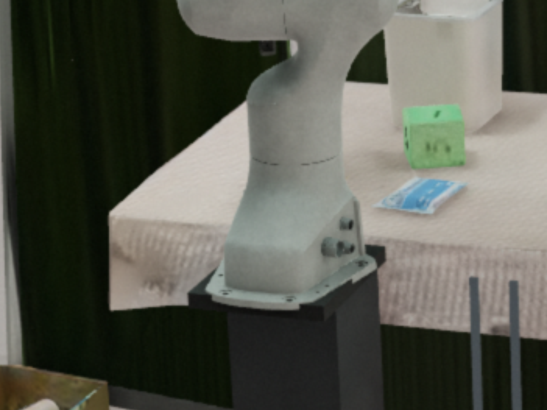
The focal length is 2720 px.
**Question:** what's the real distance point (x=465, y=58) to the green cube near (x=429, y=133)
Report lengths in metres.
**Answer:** 0.16

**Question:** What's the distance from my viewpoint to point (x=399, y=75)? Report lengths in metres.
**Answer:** 3.73

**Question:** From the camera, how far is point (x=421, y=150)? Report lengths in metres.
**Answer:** 3.58

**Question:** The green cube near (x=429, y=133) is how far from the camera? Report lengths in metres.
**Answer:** 3.57

